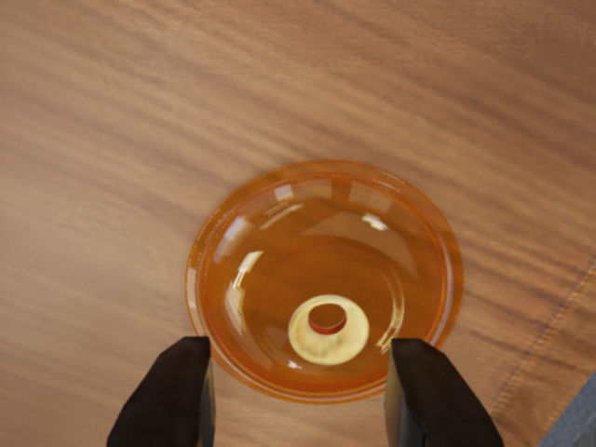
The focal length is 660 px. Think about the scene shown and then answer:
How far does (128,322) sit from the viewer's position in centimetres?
21.9

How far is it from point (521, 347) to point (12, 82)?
18.2 cm

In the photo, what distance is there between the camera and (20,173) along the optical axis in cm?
19.7

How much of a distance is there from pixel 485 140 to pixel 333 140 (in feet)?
0.148

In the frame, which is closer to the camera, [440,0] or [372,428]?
[440,0]

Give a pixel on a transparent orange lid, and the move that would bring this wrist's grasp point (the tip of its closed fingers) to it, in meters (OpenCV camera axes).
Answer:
(284,331), offset (-0.005, -0.004, 0.043)

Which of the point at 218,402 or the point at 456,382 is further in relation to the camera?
the point at 218,402

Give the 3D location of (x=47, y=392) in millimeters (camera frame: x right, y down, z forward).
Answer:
(-87, 59, 230)

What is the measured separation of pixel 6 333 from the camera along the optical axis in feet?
0.723

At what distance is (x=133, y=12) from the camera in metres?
0.179

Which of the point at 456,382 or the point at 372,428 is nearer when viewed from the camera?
the point at 456,382

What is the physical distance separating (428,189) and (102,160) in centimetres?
9.8

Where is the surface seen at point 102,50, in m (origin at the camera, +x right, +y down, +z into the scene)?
(-0.054, -0.048, 0.183)

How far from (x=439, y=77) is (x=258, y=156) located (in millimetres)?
57

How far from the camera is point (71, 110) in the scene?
190mm

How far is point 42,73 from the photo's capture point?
0.185 m

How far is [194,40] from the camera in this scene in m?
0.182

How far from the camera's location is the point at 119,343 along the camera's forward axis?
222 millimetres
